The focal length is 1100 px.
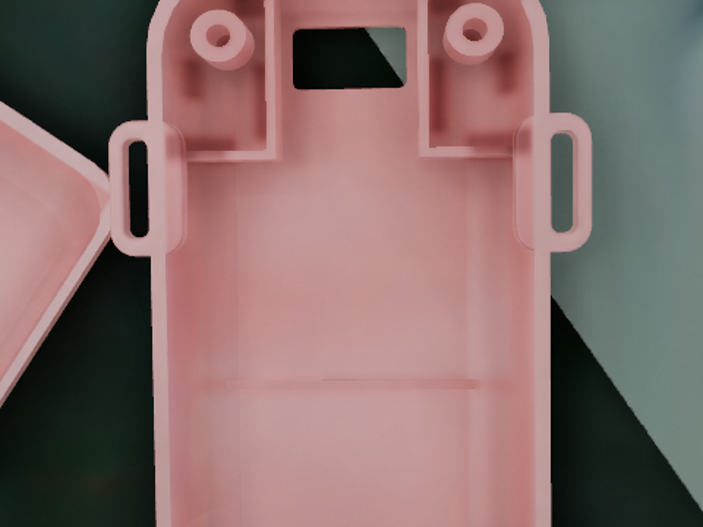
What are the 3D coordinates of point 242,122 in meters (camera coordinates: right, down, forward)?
(-0.012, -0.016, 0.125)

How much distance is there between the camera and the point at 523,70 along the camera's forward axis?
0.388ft

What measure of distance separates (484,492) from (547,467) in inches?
0.45

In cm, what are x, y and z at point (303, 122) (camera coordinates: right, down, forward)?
(-0.5, -1.6, 12.5)

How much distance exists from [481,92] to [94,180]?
0.04 meters

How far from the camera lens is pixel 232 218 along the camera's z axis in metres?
0.12

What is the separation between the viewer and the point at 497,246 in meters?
0.12

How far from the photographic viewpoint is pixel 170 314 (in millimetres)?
119

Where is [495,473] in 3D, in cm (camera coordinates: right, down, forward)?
(1.6, 2.4, 12.5)

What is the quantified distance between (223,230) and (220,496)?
0.03 m

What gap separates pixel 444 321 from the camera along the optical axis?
0.12m

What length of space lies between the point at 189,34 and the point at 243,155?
0.051 feet

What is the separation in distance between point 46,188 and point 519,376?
5.8cm

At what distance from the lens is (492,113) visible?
0.403ft

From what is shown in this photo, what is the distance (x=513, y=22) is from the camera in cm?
11.9

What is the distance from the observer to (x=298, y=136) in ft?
0.41

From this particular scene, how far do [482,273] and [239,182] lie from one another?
2.9 centimetres

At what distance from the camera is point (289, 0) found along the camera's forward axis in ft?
0.41
